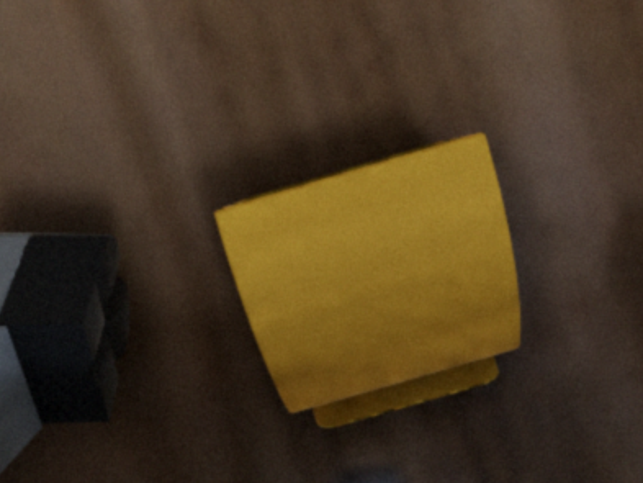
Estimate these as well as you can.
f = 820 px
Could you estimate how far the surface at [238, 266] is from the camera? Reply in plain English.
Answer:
9.3 centimetres from the camera.
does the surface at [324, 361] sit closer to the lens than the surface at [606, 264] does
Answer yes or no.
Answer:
yes
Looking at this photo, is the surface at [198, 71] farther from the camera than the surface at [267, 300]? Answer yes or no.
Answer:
yes
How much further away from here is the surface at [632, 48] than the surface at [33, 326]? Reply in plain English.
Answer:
by 3.4 centimetres
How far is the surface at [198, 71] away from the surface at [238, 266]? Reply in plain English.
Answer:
Close to 4.2 centimetres.
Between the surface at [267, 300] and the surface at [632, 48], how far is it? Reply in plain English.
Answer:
Best guess: 6.9 centimetres.
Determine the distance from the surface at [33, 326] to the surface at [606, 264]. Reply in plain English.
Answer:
About 8.3 centimetres apart.
